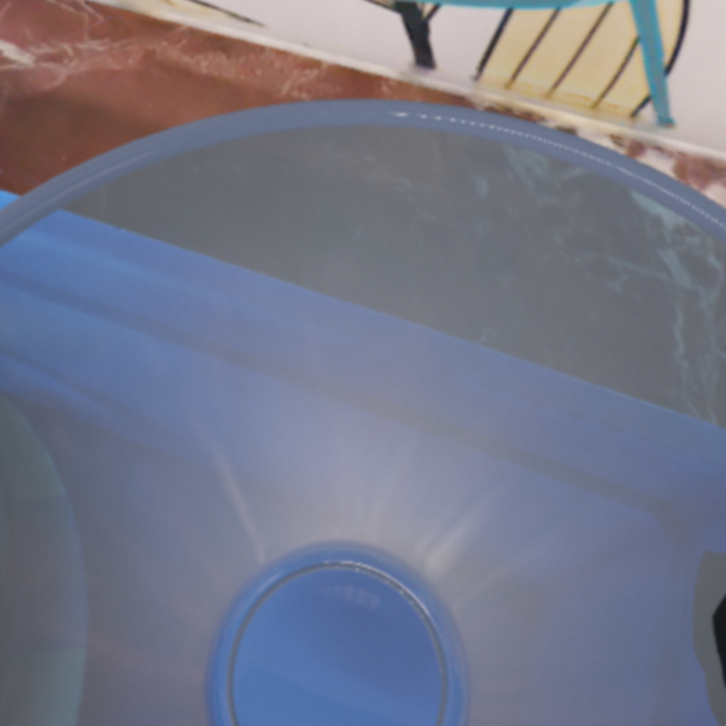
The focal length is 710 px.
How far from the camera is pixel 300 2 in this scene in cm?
31.6

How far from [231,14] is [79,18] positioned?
0.237ft

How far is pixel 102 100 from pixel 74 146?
0.03 metres

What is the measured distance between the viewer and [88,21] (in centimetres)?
30.3

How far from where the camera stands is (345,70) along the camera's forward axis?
296 millimetres

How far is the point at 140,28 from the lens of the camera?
0.991ft

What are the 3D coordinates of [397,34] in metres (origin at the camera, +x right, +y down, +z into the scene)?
(0.016, -0.152, 0.316)

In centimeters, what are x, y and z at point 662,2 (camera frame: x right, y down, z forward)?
(11.5, -13.9, 26.9)

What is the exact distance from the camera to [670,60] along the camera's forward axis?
0.948ft

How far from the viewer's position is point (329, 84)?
11.52 inches

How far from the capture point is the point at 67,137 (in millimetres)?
276

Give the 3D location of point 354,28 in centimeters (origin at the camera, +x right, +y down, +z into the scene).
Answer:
(-0.4, -15.7, 32.0)

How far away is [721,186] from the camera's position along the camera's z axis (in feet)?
0.91

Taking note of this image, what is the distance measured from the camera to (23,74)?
289mm
